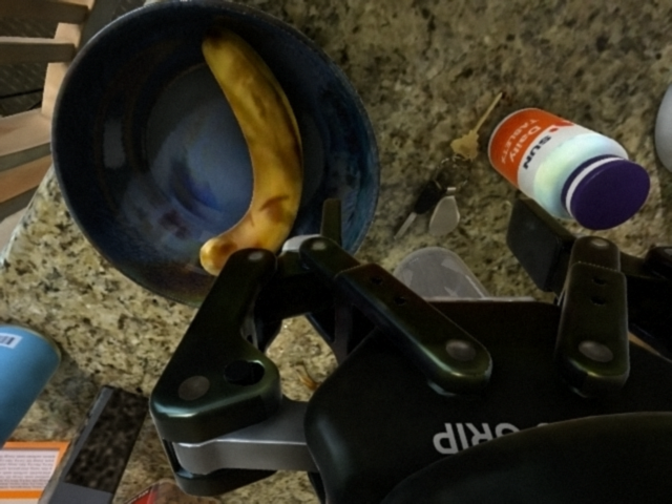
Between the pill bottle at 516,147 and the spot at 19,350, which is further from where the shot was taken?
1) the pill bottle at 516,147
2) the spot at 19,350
2
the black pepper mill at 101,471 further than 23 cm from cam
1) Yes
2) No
1
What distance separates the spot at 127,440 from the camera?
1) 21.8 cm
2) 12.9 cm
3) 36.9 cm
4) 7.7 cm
3
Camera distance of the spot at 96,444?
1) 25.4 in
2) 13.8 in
2
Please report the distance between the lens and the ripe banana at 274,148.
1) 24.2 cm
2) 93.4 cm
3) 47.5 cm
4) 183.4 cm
1
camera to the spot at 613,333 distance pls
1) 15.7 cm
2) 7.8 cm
2
